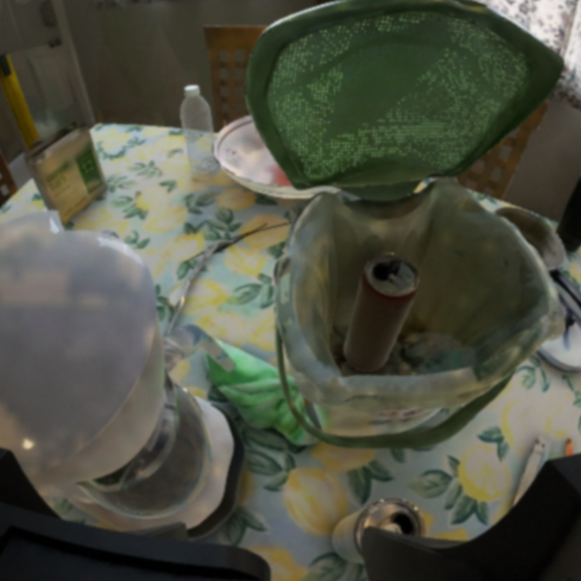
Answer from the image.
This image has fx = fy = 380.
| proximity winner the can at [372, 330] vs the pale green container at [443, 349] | the can |
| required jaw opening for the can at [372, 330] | 2 inches |
